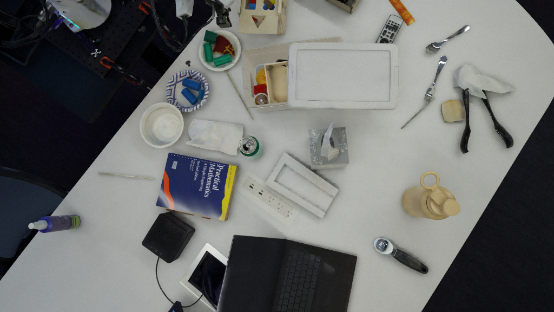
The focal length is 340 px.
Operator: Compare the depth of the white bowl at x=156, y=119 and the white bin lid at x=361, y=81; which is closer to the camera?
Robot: the white bin lid
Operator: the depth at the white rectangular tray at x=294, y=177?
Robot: 1135 mm
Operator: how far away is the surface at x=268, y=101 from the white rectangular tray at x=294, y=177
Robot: 261 mm
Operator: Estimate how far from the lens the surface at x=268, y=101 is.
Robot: 1112 mm
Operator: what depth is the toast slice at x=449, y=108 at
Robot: 1108 mm
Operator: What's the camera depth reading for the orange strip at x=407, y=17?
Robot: 1165 mm
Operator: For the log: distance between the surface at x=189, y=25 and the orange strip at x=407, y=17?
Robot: 1369 mm
